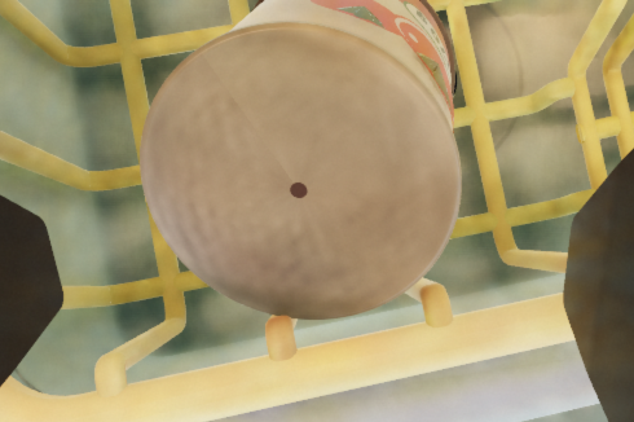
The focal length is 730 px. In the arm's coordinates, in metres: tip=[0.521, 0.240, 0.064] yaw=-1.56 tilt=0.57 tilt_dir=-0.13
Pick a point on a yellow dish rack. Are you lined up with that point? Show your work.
Yellow dish rack: pixel (536, 326)
Going straight down, the gripper lands at: (316, 265)
Error right in the image ≈ 0.034 m
Error up in the image ≈ -0.009 m
Image right, in the arm's axes = (cos(yaw), sin(yaw)) = (cos(-1.56), sin(-1.56)) = (0.011, -1.000)
Image up, in the arm's axes = (-sin(yaw), cos(yaw)) = (1.000, 0.011)
Move = error right × image right + error up × image up = 0.034 × (0.011, -1.000) + (-0.009) × (1.000, 0.011) = (-0.009, -0.034) m
New position = tip + move = (0.521, 0.240) + (-0.009, -0.034) = (0.512, 0.206) m
Length of the move = √((-0.009)² + (-0.034)²) = 0.035 m
Lined up (within 0.02 m)? 0.035 ≥ 0.02, so no
